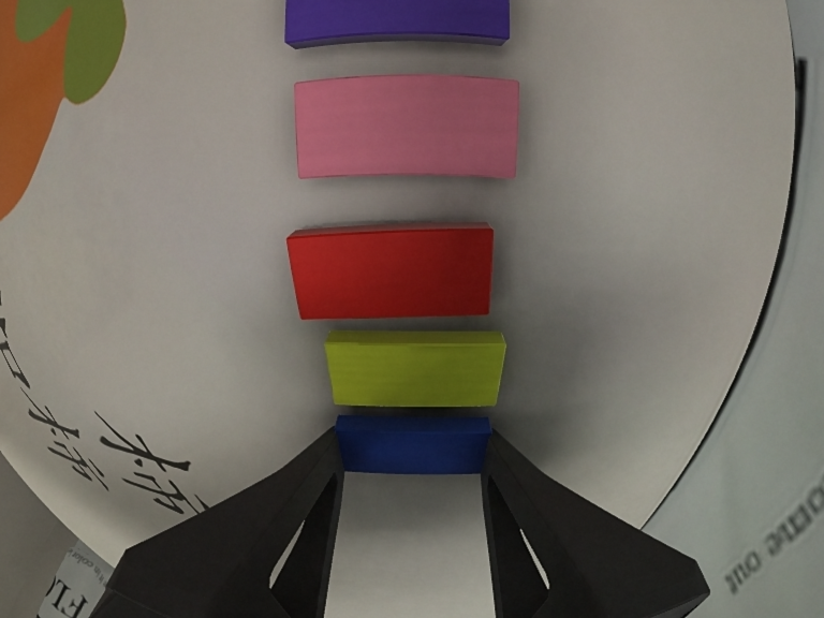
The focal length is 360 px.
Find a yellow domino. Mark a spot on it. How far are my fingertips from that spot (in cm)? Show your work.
Where the fingertips would meet: pixel (412, 443), depth ≈ 10.6 cm
Yellow domino: pixel (471, 378), depth ≈ 8.9 cm
Forward = object depth − fingertip depth = 8.9 − 10.6 = -1.7 cm
Right of the fingertips ≈ 1.5 cm
Down from the fingertips ≈ -2.4 cm
Total distance = √(forward² + right² + down²) = √((-1.7)² + 1.5² + (-2.4)²) = 3.3 cm
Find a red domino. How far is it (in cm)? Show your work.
Position in the image: (363, 280)
Edge pixels: (292, 273), (492, 268)
Apparent size = √((492 − 292)² + (273 − 268)²) = 200 px
Actual size ≈ 4.4 cm
Depth = focal length × actual size ÷ apparent size = 360 × 4.4 ÷ 200 = 7.9 cm
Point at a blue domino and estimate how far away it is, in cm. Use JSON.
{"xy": [457, 440], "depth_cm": 9.6}
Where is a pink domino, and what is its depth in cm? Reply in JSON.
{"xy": [445, 143], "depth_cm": 6.4}
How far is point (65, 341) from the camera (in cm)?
9.8
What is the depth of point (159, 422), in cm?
11.4
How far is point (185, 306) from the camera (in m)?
0.089
